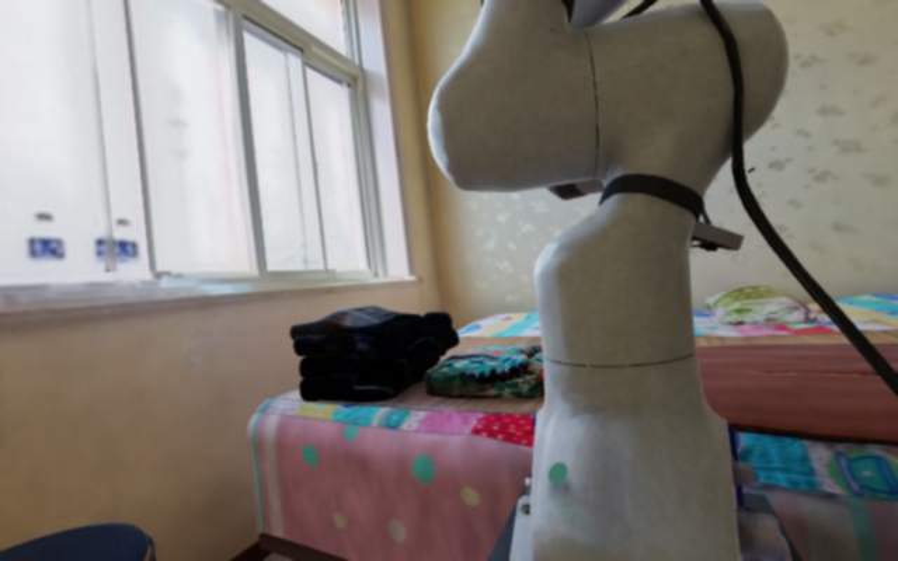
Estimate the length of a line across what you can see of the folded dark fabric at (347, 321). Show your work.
True span ~ 26.6 cm
Opposite edges: (290, 329), (408, 314)
Span in pixels = sqrt((408 - 290)**2 + (329 - 314)**2) = 119 px
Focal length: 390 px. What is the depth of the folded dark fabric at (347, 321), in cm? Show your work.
Distance = focal length * true span / span in pixels = 390 * 26.6 / 119 = 87.2 cm
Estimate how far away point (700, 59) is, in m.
0.240
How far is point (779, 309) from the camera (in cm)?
129.6
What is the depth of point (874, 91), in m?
1.434
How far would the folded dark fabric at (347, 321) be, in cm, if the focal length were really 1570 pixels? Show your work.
Distance = focal length * true span / span in pixels = 1570 * 26.6 / 119 = 350.9 cm
